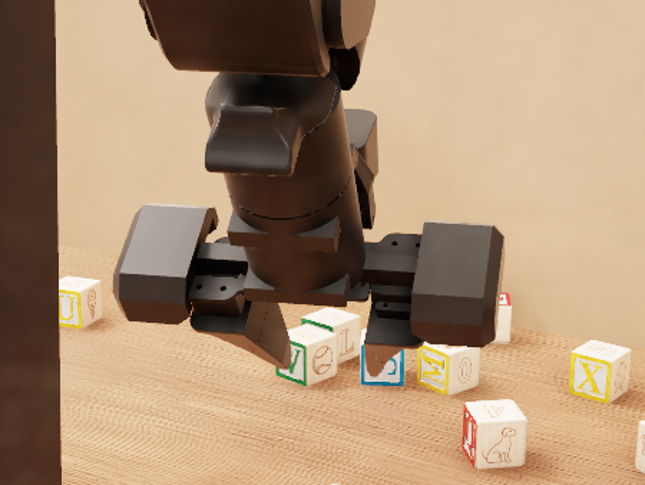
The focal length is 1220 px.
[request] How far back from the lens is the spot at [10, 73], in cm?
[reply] The spot at [10, 73] sits about 23.9 cm away.
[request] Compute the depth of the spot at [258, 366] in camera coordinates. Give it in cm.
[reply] That's 83.9 cm.
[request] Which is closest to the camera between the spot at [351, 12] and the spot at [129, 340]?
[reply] It's the spot at [351, 12].
